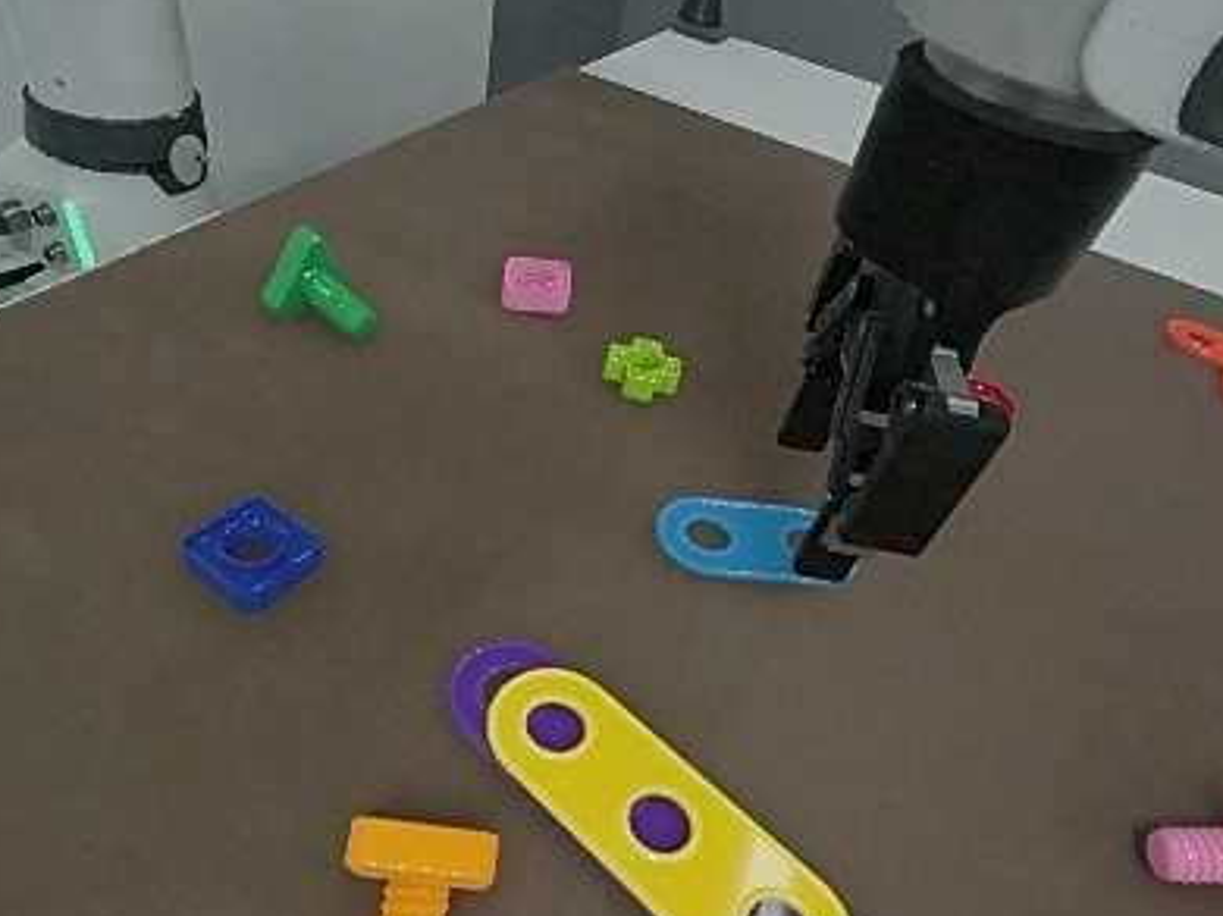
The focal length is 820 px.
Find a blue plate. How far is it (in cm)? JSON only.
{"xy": [757, 559], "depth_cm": 39.4}
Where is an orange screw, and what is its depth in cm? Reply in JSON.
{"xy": [431, 864], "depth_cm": 23.3}
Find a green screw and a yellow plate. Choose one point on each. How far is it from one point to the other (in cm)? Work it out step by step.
Green screw: pixel (283, 293), depth ≈ 46.1 cm
Yellow plate: pixel (600, 779), depth ≈ 29.8 cm
Offset across the image ≈ 29.0 cm
Depth offset = 46.1 - 29.8 = 16.3 cm
Straight-line distance = √(offset across the image² + depth offset²) = √(29.0² + 16.3²) = 33.3 cm
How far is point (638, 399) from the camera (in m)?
0.48
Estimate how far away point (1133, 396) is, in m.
0.57
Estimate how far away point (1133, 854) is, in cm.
32.2
